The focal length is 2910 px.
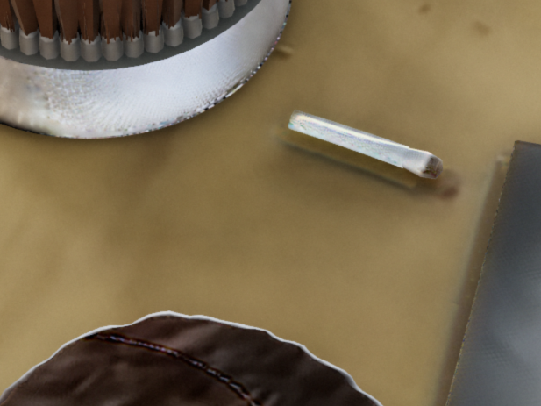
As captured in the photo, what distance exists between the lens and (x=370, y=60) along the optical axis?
0.603m

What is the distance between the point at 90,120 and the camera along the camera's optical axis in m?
0.588

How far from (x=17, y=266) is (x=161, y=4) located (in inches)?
2.32

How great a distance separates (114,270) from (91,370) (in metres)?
0.078

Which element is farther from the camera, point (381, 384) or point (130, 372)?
point (381, 384)

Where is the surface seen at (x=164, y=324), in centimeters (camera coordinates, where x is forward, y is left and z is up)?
(50.2, 1.8, -2.1)

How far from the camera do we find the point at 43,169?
0.587m

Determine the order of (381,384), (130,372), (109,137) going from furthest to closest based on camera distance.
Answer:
1. (109,137)
2. (381,384)
3. (130,372)

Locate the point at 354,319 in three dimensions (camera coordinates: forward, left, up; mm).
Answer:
(564, -16, -23)

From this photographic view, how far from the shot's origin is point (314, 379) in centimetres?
49.5

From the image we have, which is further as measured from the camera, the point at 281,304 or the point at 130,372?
the point at 281,304

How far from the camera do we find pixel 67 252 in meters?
0.574

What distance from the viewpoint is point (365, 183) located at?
584 millimetres

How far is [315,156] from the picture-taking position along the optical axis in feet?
1.928

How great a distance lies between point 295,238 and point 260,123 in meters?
0.030

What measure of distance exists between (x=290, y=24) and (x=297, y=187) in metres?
0.042

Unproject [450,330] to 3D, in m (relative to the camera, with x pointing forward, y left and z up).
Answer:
(0.562, -0.035, -0.025)

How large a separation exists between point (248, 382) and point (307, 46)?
12.9 cm

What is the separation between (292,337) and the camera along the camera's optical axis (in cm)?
56.2

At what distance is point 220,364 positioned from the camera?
496mm

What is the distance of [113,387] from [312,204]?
0.100m

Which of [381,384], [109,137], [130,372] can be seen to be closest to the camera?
[130,372]

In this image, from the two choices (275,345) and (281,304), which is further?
(281,304)
